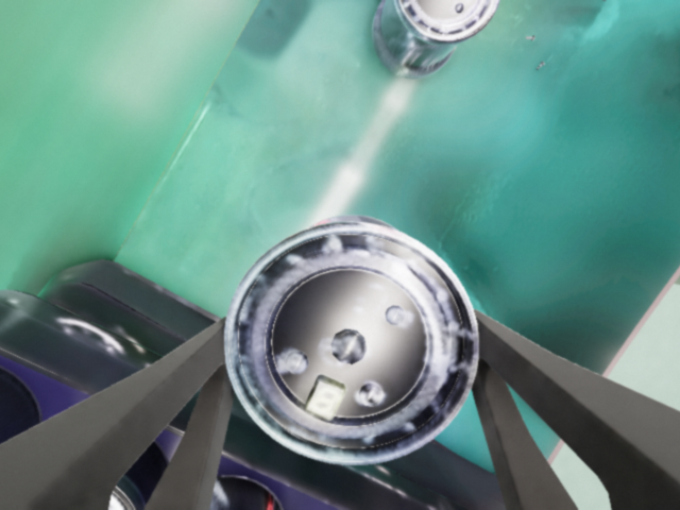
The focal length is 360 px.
Q: How far does the camera sit from the surface at (449,142)? A rough figure will do.
A: 13 inches
Q: Check: the dark housing located at (356,340) nearer than 2 inches to camera? Answer yes or no.
A: No
Q: i need the depth for the surface at (384,7)
A rough figure will do.
A: 11 inches
Q: How far are the surface at (449,142) and the dark housing located at (356,340) from each other? A rough figure will do.
A: 10 inches
Q: How far off is the surface at (628,126) from whoever took this picture? A rough figure will do.
A: 13 inches
Q: If you measured straight from the surface at (638,133) to the surface at (486,456) with a ruler, what would you get? A rough figure will do.
A: 13 inches
Q: Measure the straight-line distance from the surface at (283,185) to the surface at (594,128). A rough figure will do.
A: 11 inches
Q: Please give distance of the surface at (384,7) from the surface at (628,126). A rough figure will do.
A: 10 inches
